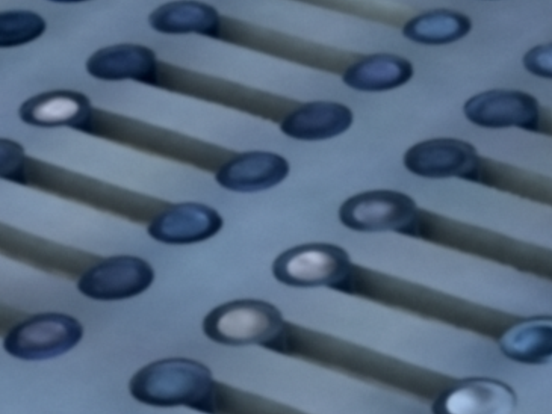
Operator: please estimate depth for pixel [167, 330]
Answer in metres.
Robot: 0.450
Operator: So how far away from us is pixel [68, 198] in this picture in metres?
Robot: 0.489
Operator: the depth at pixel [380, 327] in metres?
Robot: 0.446
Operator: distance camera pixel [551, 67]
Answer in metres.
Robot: 0.499
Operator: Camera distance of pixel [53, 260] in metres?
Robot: 0.473
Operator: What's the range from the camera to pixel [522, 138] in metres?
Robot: 0.483
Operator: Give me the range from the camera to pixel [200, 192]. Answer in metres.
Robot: 0.478
